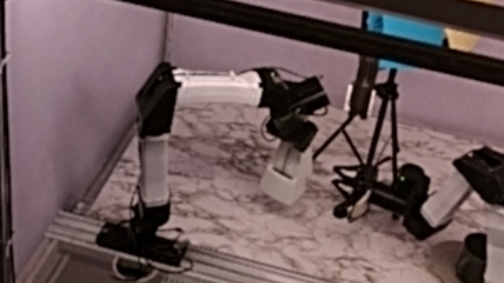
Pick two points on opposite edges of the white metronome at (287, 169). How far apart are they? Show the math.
Actual size ≈ 10.9 cm
Opposite edges: (270, 161), (310, 181)
Apparent size = √((310 - 270)² + (181 - 161)²) = 45 px
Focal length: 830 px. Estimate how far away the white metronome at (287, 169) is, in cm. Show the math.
Distance from the camera = focal length · actual size / apparent size = 830 · 10.9 / 45 = 201.0 cm
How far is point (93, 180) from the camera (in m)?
2.115
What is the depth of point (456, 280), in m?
1.897
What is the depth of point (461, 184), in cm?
170.2
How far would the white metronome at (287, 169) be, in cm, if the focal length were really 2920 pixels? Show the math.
Distance from the camera = focal length · actual size / apparent size = 2920 · 10.9 / 45 = 707.3 cm
